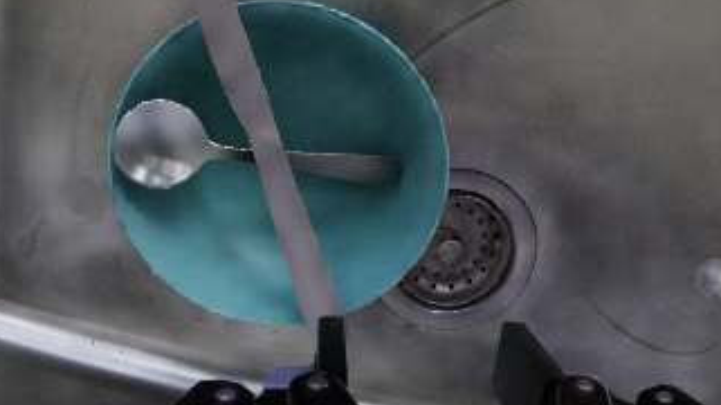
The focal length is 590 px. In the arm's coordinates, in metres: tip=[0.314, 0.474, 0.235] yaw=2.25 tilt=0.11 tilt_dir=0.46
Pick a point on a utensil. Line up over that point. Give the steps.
Utensil: at (311, 284)
Where the gripper would land: (387, 177)
Error right in the picture: about -0.038 m
Error up in the picture: about -0.046 m
Picture right, in the arm's axes = (cos(yaw), sin(yaw)) = (cos(2.25), sin(2.25)) = (-0.628, 0.778)
Picture up, in the arm's axes = (-sin(yaw), cos(yaw)) = (-0.778, -0.628)
Move = error right * picture right + error up * picture up = -0.038 * (-0.628, 0.778) + (-0.046) * (-0.778, -0.628) = (0.060, -0.001) m
New position = tip + move = (0.314, 0.474) + (0.060, -0.001) = (0.374, 0.473) m
Distance to move = sqrt(0.060^2 + (-0.001)^2) = 0.060 m
Lined up before moving (within 0.02 m)? 0.060 >= 0.02, so no
